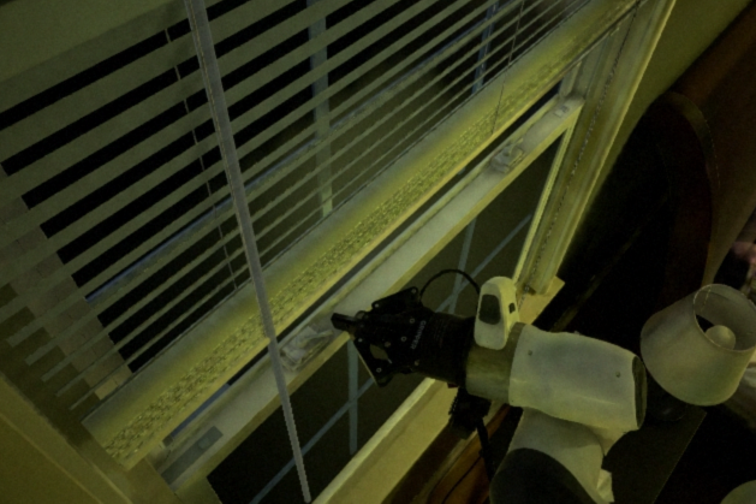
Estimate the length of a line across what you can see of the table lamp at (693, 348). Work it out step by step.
True span ≈ 22.5 cm
Endpoints: (671, 304), (721, 402)
Apparent span = √((721 − 671)² + (402 − 304)²) = 110 px
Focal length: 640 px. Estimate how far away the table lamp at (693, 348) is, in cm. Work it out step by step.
Depth = focal length × true span / apparent span = 640 × 22.5 / 110 = 130.9 cm
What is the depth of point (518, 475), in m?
0.614
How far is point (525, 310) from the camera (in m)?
1.527
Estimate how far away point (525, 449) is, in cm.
64.1
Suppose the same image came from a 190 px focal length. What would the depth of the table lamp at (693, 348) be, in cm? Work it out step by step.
Depth = focal length × true span / apparent span = 190 × 22.5 / 110 = 38.9 cm
